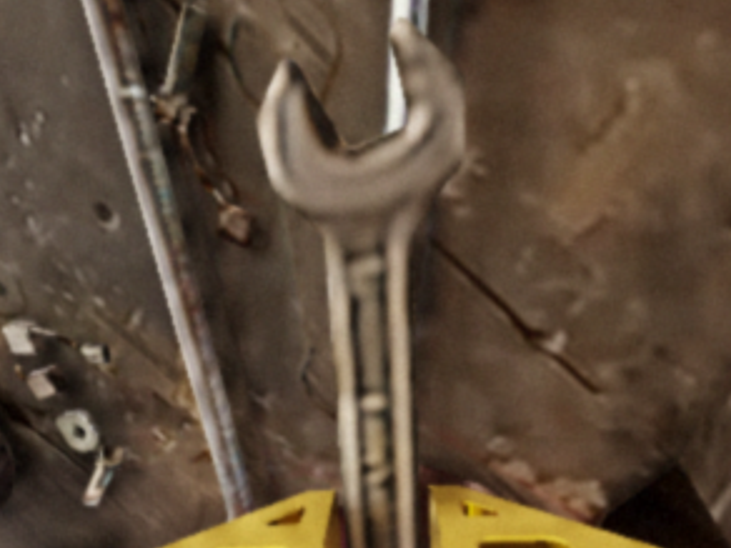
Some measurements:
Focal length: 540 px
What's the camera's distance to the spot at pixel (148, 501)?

Roughly 19 cm

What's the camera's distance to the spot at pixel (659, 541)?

Roughly 14 cm

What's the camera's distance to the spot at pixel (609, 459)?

Roughly 14 cm

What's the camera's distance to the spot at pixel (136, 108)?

Roughly 13 cm

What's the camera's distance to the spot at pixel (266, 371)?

Roughly 16 cm

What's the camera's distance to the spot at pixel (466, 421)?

Roughly 15 cm

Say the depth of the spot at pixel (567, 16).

Roughly 11 cm

